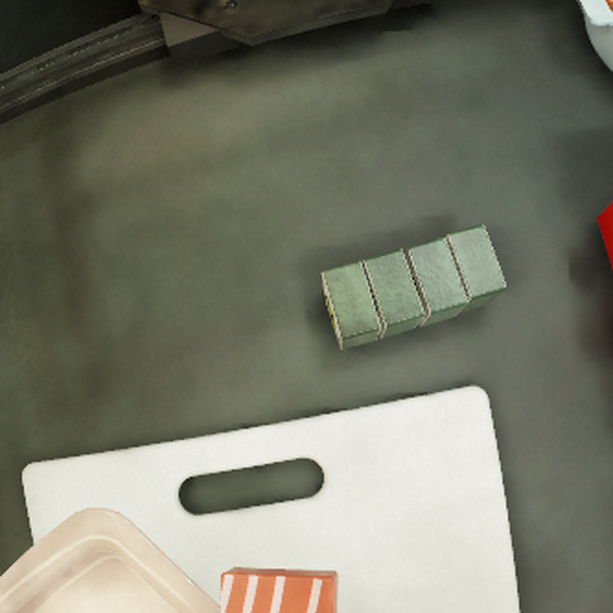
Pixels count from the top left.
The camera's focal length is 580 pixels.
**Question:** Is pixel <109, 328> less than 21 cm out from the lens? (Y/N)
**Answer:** N.

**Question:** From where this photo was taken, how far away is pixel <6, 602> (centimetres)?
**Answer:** Approximately 16.6 cm.

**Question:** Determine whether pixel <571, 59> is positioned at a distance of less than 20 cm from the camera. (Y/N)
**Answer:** N.

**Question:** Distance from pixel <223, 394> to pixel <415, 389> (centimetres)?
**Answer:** Approximately 10.6 cm.

